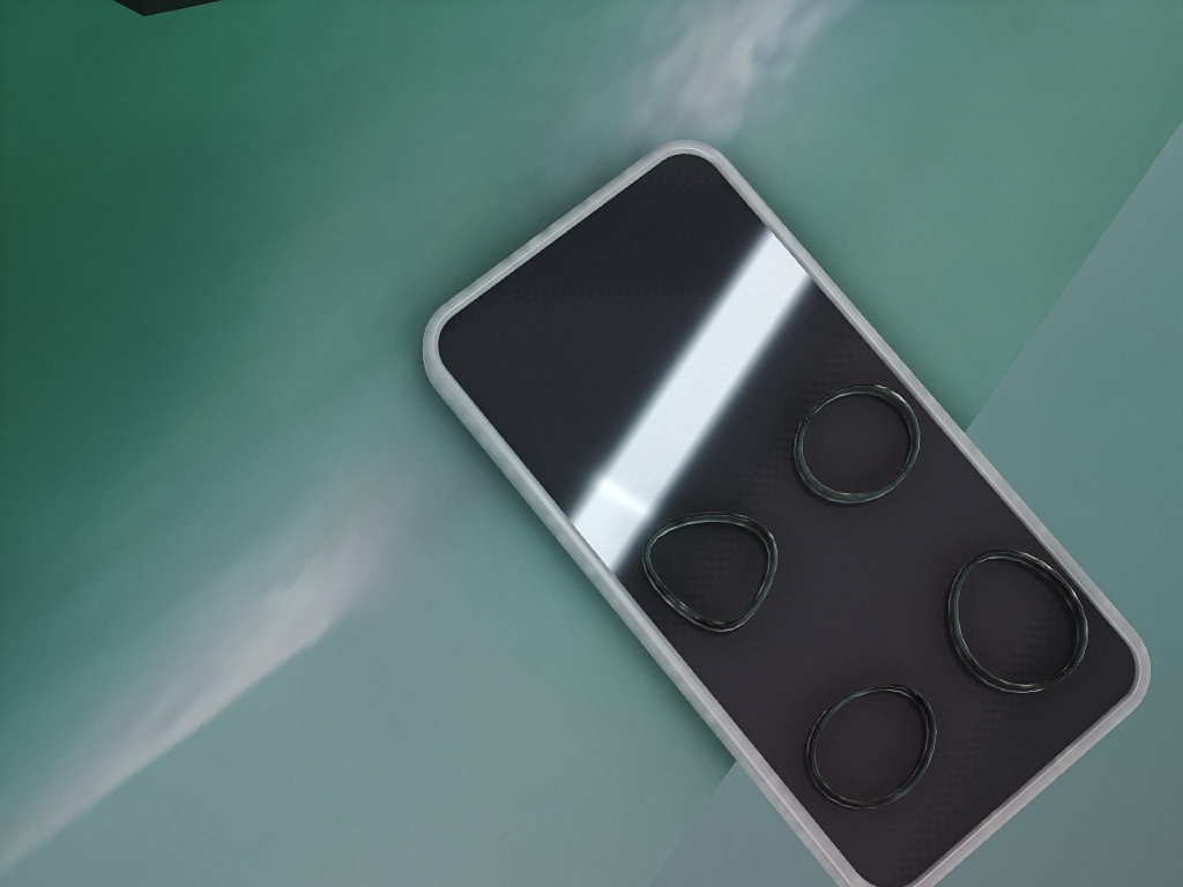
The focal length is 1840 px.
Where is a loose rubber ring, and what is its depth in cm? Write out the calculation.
Location: (758, 529)
Edge pixels: (660, 526), (763, 599)
Apparent span = √((763 - 660)² + (599 - 526)²) = 126 px
Real span ≈ 2.6 cm
Depth = focal length · real span / apparent span = 1840 · 2.6 / 126 = 38.0 cm
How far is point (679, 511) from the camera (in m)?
0.393
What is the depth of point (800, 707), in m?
0.385
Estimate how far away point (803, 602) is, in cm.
39.0
